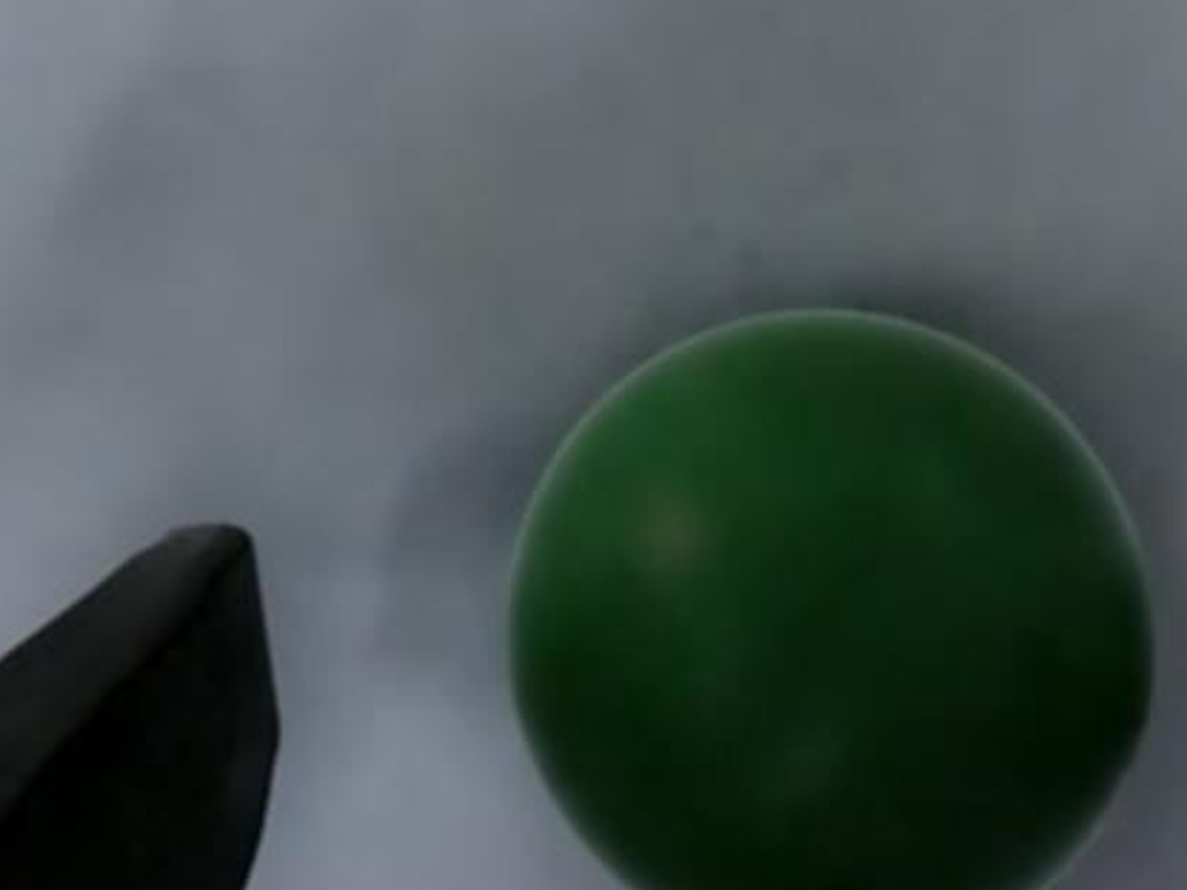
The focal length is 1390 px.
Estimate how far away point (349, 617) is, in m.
0.12
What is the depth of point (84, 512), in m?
0.12
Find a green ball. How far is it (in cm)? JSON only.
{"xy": [826, 623], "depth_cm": 7.6}
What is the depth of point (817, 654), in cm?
7.6
